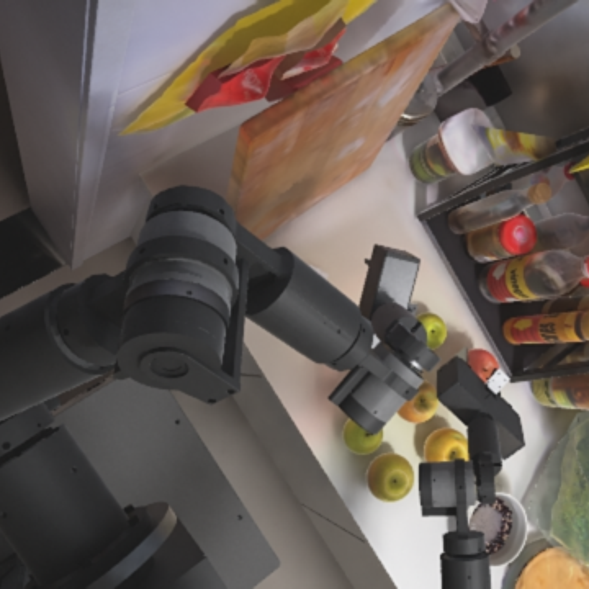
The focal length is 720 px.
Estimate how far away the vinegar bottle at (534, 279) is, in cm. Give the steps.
True size ≈ 7.0 cm
Edge pixels: (531, 255), (537, 297)
Apparent size = √((537 − 531)² + (297 − 255)²) = 42 px
Depth = focal length × true size ÷ apparent size = 720 × 7.0 ÷ 42 = 120.0 cm
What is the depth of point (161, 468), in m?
1.496
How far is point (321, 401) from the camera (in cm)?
117.5
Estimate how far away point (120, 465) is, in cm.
146.3
